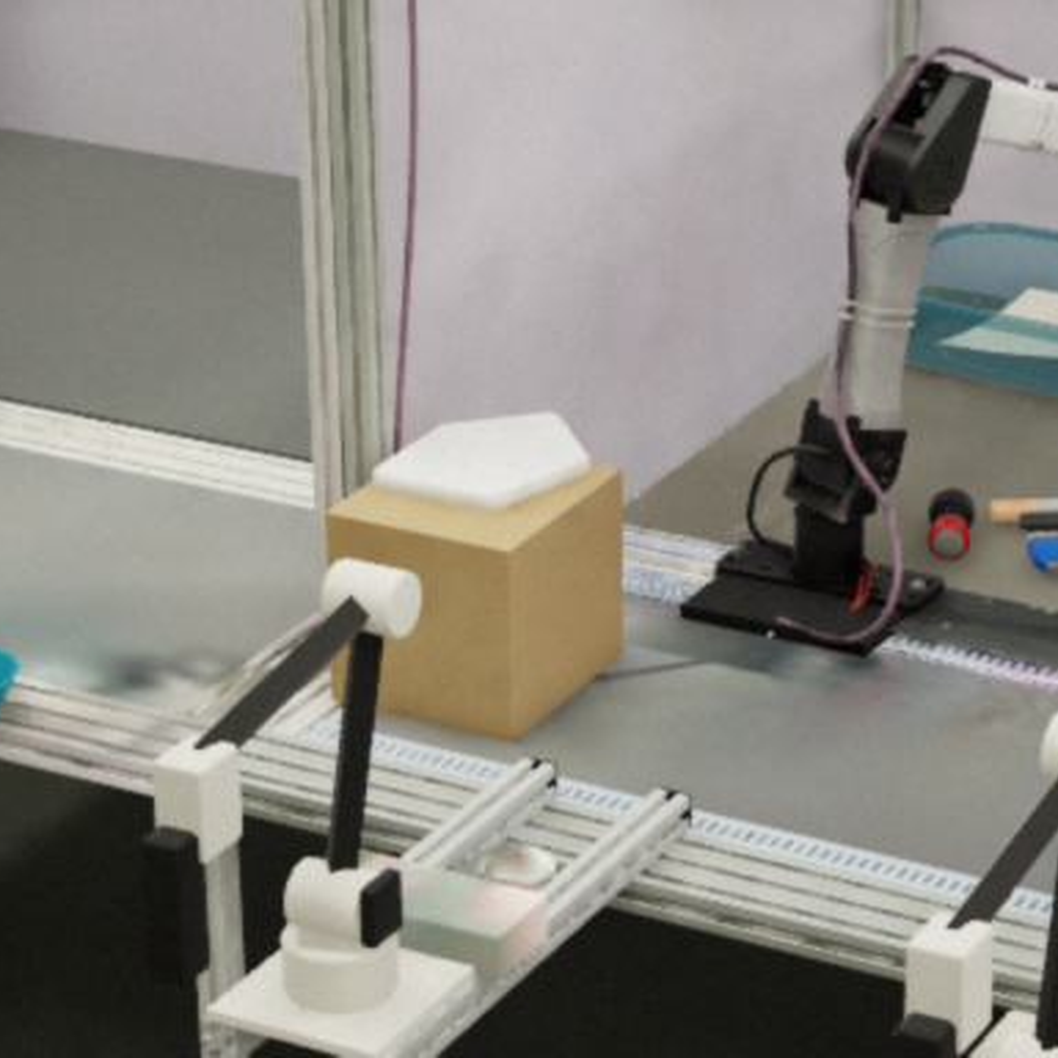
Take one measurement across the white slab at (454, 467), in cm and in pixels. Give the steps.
Real span ≈ 18.3 cm
Edges: (372, 477), (586, 453)
Span in pixels = √((586 - 372)² + (477 - 453)²) = 215 px
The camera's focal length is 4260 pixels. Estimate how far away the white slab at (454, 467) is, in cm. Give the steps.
Distance = focal length × real span / span in pixels = 4260 × 18.3 / 215 = 362.6 cm
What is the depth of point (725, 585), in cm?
376.2
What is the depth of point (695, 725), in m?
3.534
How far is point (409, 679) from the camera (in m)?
3.531
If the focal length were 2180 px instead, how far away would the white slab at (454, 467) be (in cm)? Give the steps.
Distance = focal length × real span / span in pixels = 2180 × 18.3 / 215 = 185.6 cm
